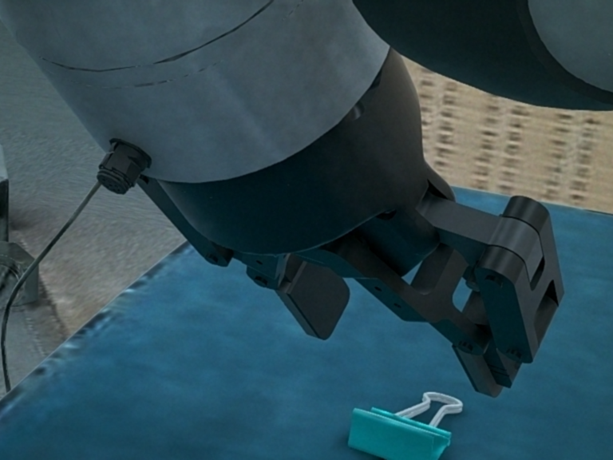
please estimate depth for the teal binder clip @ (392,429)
Maybe 20.1 in.

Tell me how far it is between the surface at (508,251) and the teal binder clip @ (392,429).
About 5.6 in, straight-line.

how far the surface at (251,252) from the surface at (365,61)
2.8 in or so.

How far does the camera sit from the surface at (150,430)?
The surface at (150,430) sits about 20.6 in away.

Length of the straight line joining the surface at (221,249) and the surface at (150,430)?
Estimated: 3.3 in.

